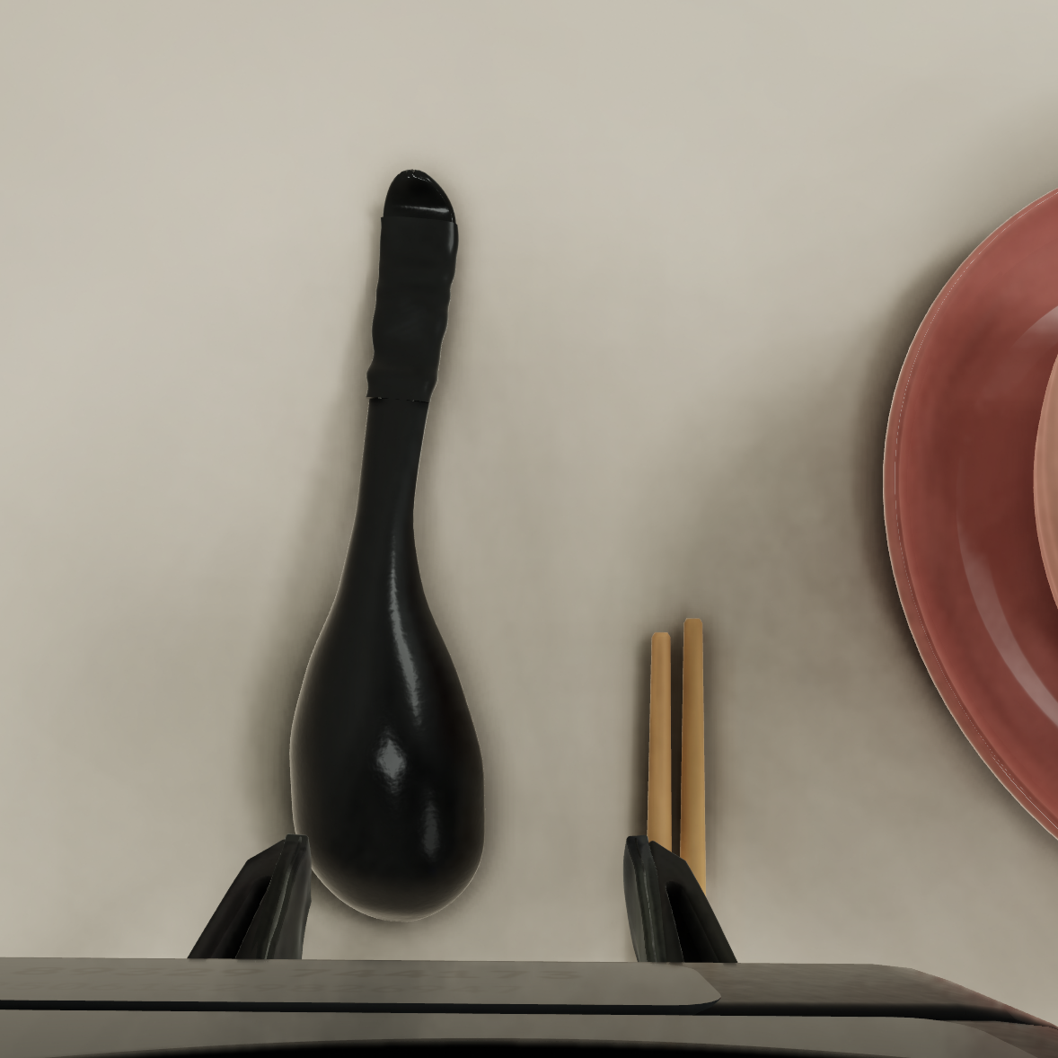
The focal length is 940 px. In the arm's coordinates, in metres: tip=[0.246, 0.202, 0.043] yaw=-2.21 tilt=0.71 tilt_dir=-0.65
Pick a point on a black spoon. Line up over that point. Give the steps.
Black spoon: pixel (374, 648)
Where the gripper would land: (480, 834)
Error right in the picture ≈ -0.019 m
Error up in the picture ≈ 0.036 m
Picture right, in the arm's axes = (cos(yaw), sin(yaw)) = (cos(-2.21), sin(-2.21)) = (-0.597, -0.803)
Picture up, in the arm's axes = (-sin(yaw), cos(yaw)) = (0.803, -0.597)
Move = error right × picture right + error up × picture up = -0.019 × (-0.597, -0.803) + 0.036 × (0.803, -0.597) = (0.040, -0.006) m
New position = tip + move = (0.246, 0.202) + (0.040, -0.006) = (0.286, 0.196) m
Length of the move = √(0.040² + (-0.006)²) = 0.040 m
Already lined up (within 0.02 m)? 0.040 ≥ 0.02, so no
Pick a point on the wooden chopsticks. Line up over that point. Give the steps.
Wooden chopsticks: pixel (694, 812)
Where the gripper would land: (480, 834)
Error right in the picture ≈ 0.043 m
Error up in the picture ≈ 0.004 m
Picture right, in the arm's axes = (cos(yaw), sin(yaw)) = (cos(-2.21), sin(-2.21)) = (-0.597, -0.803)
Picture up, in the arm's axes = (-sin(yaw), cos(yaw)) = (0.803, -0.597)
Move = error right × picture right + error up × picture up = 0.043 × (-0.597, -0.803) + 0.004 × (0.803, -0.597) = (-0.022, -0.037) m
New position = tip + move = (0.246, 0.202) + (-0.022, -0.037) = (0.224, 0.165) m
Length of the move = √((-0.022)² + (-0.037)²) = 0.043 m
Already lined up (within 0.02 m)? 0.043 ≥ 0.02, so no
